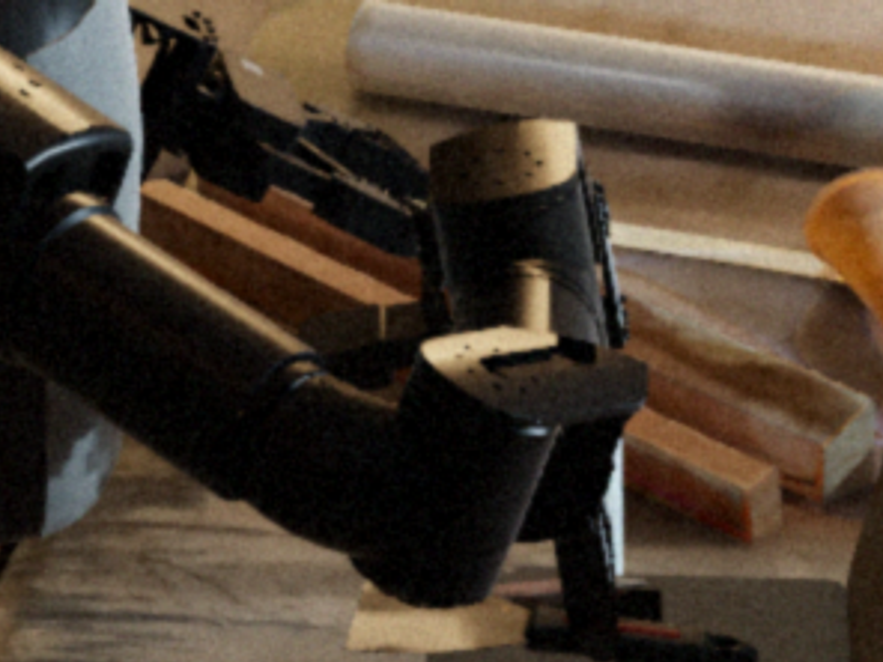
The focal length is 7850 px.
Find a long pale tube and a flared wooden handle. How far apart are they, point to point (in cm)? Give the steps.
Long pale tube: at (747, 117), depth ≈ 507.3 cm
Flared wooden handle: at (878, 254), depth ≈ 487.2 cm
Gap in the image plane ≈ 12.2 cm
Depth gap = 507.3 - 487.2 = 20.1 cm
Total distance = √(gap in the image plane² + depth gap²) = √(12.2² + 20.1²) = 23.5 cm
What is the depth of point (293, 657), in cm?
458.5
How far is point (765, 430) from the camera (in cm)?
472.5
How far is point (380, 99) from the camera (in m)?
5.190
